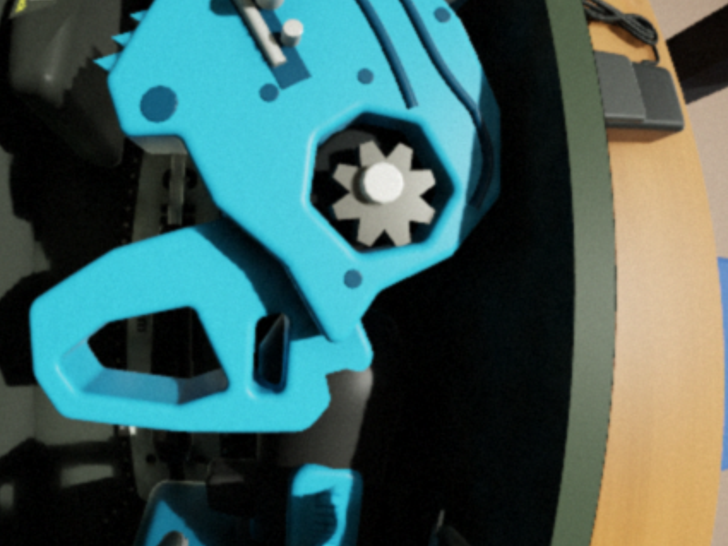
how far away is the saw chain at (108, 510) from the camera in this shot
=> 6.2 in
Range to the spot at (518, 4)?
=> 4.0 in
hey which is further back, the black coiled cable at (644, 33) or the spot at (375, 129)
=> the black coiled cable at (644, 33)
